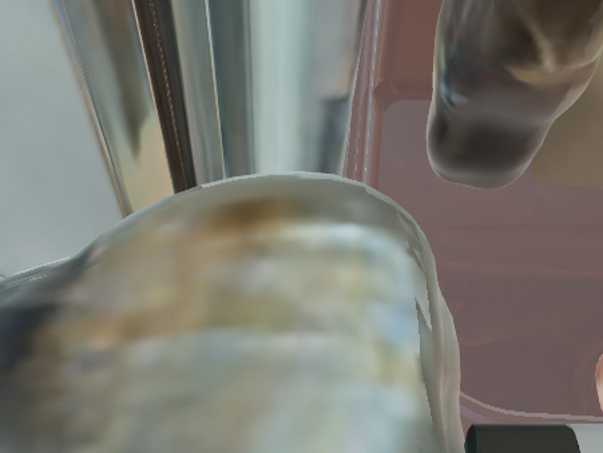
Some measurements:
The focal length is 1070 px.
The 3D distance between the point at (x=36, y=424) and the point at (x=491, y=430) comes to 4.4 cm.
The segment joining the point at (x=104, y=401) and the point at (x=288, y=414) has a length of 1.7 cm.
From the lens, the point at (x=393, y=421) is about 9.8 cm away.
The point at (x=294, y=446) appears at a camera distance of 9.3 cm.
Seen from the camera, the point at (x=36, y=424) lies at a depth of 9.5 cm.
